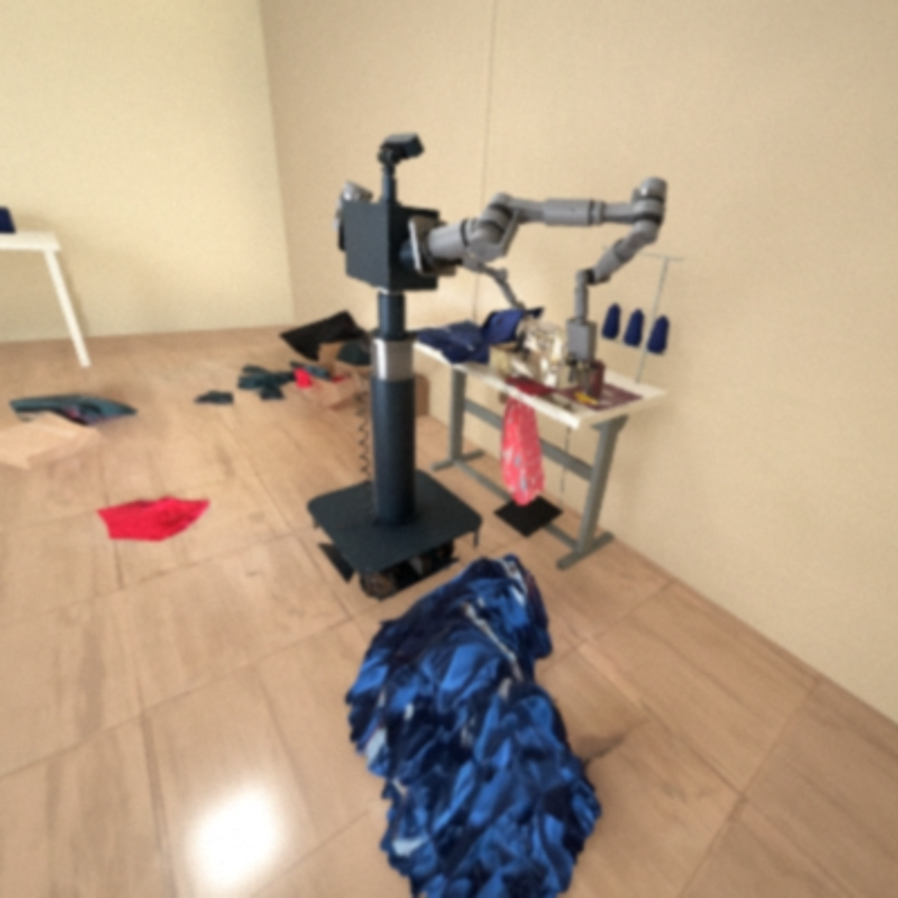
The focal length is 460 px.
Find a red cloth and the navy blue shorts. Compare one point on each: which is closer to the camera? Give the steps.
Red cloth: at (173, 517), depth ≈ 197.7 cm
Navy blue shorts: at (501, 328), depth ≈ 172.7 cm
Comparison: 172.7 < 197.7
Closer to the camera: navy blue shorts
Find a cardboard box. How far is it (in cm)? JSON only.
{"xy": [317, 396], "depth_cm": 310.4}
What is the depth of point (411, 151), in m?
1.229
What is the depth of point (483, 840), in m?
1.063
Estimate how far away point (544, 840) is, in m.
1.083
